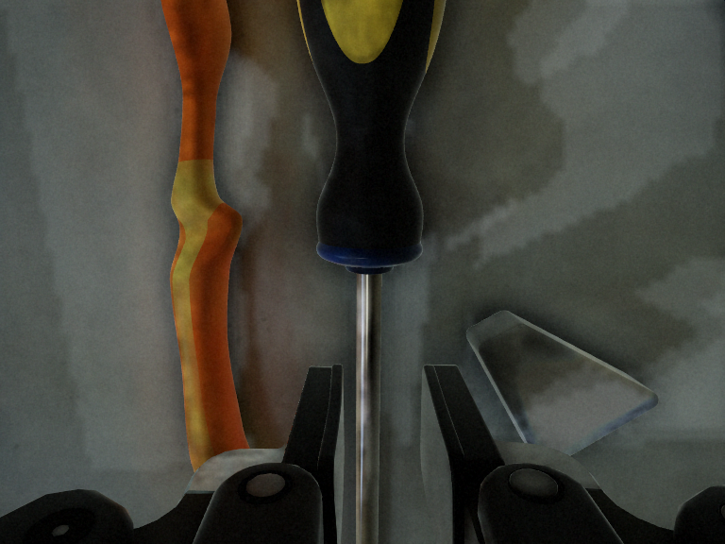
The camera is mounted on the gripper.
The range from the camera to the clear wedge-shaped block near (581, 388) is 10.3 cm.
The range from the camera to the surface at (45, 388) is 11.8 cm.
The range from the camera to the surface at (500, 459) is 6.1 cm.
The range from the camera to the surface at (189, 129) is 9.2 cm.
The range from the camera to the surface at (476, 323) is 11.7 cm.
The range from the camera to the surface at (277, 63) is 10.5 cm.
